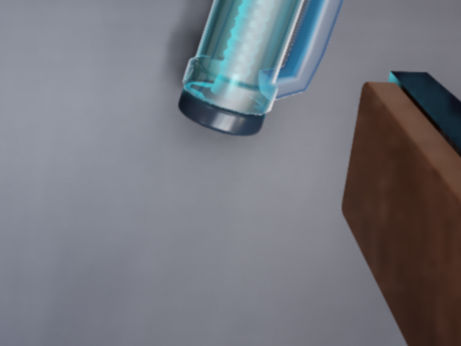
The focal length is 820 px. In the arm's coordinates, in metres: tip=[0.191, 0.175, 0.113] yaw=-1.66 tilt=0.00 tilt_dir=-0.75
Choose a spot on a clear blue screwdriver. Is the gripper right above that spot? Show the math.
Clear blue screwdriver: at (232, 82)
Where the gripper would land: (128, 15)
Offset right in the picture ≈ 0.016 m
Offset up in the picture ≈ -0.006 m
Picture right, in the arm's axes = (cos(yaw), sin(yaw)) = (cos(-1.66), sin(-1.66)) = (-0.089, -0.996)
Picture up, in the arm's axes = (-sin(yaw), cos(yaw)) = (0.996, -0.089)
Move = offset right × picture right + offset up × picture up = 0.016 × (-0.089, -0.996) + (-0.006) × (0.996, -0.089) = (-0.007, -0.015) m
Goal = tip + move = (0.191, 0.175) + (-0.007, -0.015) = (0.184, 0.160) m
Length of the move = √((-0.007)² + (-0.015)²) = 0.017 m
Lined up (within 0.02 m)? 0.017 < 0.02, so yes
